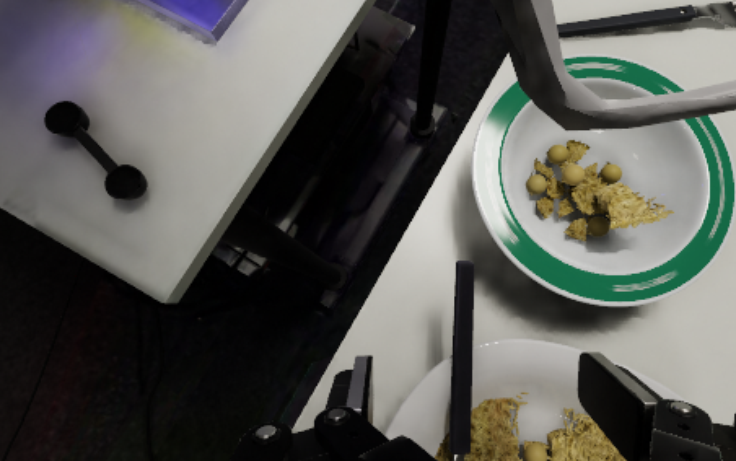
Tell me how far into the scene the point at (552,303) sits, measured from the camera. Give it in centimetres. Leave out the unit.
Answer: 25.6
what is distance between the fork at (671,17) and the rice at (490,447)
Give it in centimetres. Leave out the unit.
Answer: 35.1
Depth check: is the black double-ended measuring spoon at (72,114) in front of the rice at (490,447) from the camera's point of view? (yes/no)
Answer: No
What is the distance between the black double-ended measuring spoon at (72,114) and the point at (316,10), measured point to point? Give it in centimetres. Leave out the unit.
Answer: 18.8
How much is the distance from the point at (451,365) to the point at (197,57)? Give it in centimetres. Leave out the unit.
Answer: 27.9
